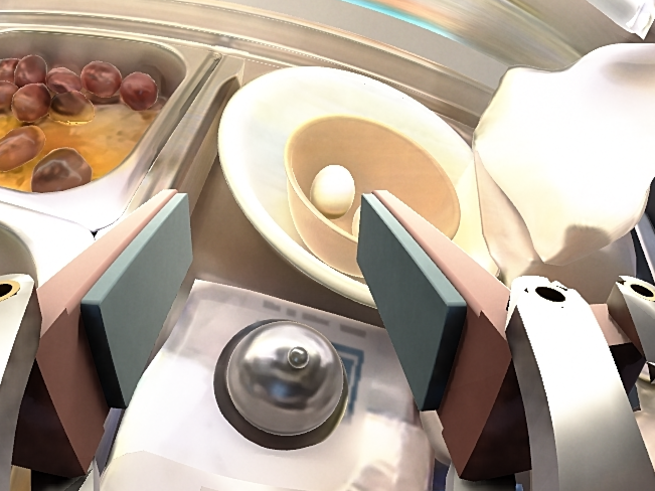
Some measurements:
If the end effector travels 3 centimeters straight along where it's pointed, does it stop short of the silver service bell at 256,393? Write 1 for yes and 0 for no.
1
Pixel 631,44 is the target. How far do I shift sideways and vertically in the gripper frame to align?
right 25.2 centimeters, up 10.7 centimeters
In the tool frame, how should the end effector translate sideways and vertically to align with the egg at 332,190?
right 4.6 centimeters, down 4.1 centimeters
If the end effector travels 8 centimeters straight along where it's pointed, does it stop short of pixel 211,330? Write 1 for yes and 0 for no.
1
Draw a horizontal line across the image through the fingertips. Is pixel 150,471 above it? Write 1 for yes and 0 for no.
0
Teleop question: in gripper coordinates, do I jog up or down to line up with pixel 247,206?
down
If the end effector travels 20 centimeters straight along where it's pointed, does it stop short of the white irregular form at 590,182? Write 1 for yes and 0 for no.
0
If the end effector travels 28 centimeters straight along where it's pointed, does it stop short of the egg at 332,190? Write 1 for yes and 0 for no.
0
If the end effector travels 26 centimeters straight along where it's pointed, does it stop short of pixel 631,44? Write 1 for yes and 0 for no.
0
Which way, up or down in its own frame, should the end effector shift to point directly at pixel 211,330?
down
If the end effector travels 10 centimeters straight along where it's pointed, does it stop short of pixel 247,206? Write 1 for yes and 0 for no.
1
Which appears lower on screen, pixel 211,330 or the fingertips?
pixel 211,330
